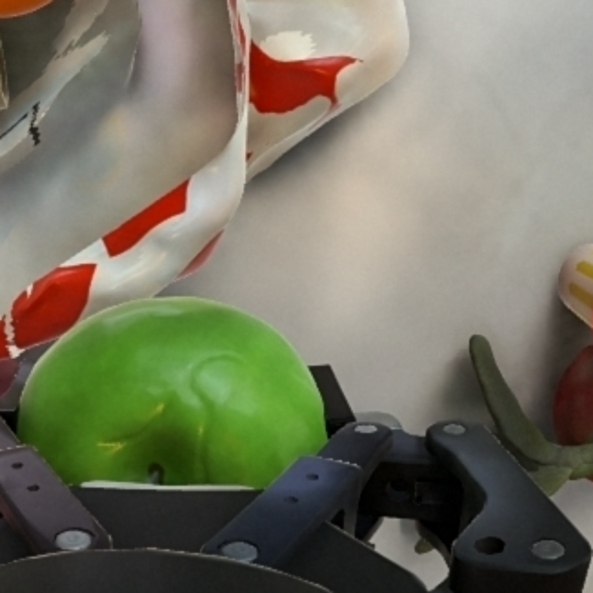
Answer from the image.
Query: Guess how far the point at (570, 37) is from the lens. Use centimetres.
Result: Estimated at 31.7 cm.
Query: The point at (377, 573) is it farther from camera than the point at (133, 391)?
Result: no
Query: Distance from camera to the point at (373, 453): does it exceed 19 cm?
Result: no
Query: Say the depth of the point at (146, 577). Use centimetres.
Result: The depth is 6.9 cm.
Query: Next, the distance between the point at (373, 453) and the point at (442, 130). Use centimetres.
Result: About 21.2 cm.
